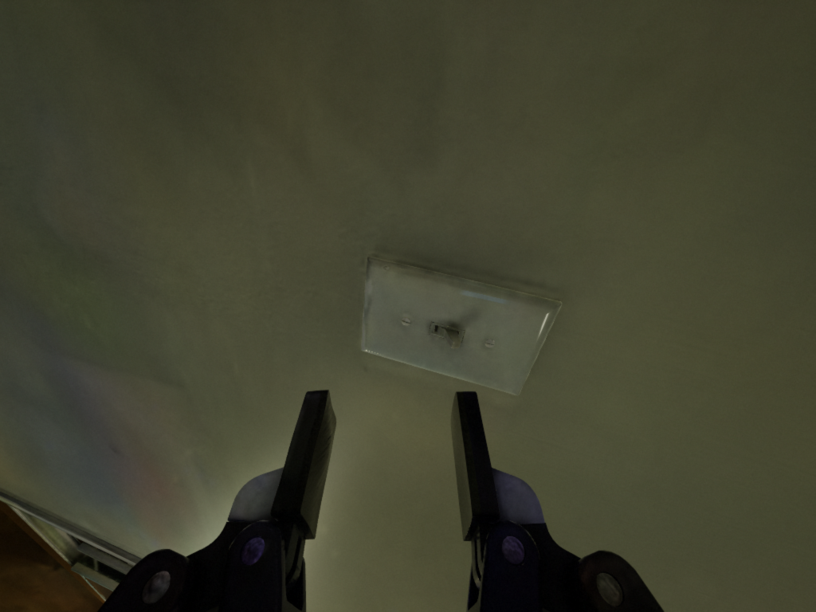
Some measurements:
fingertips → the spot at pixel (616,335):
15.4 centimetres
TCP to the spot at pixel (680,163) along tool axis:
8.5 centimetres
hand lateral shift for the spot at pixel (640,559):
22.2 centimetres right
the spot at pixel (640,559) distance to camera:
27.5 centimetres
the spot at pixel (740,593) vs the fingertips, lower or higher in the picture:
lower
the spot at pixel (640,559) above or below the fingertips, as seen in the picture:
below
